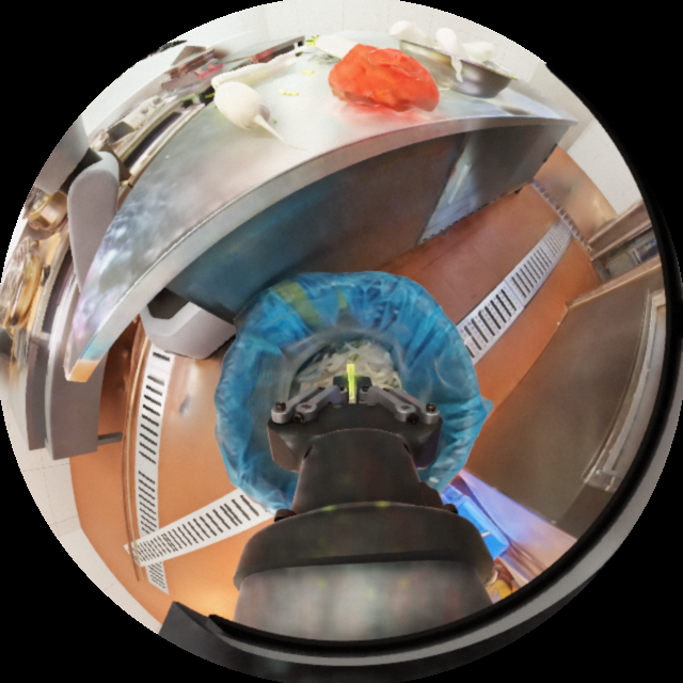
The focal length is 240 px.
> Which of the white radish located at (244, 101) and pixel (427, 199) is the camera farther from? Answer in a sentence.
Given the white radish located at (244, 101) and pixel (427, 199), the farther one from the lens is pixel (427, 199).
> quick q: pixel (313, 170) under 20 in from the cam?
yes
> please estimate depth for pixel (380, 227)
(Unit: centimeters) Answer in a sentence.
In this image, the depth of pixel (380, 227) is roughly 54.5 cm.
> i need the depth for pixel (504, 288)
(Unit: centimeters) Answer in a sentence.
From where the picture was taken, pixel (504, 288) is about 105.3 cm away.
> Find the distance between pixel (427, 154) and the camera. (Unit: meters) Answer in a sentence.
The camera is separated from pixel (427, 154) by 0.365 m.
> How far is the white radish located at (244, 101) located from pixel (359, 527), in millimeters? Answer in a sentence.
The distance separating the white radish located at (244, 101) and pixel (359, 527) is roughly 411 mm.
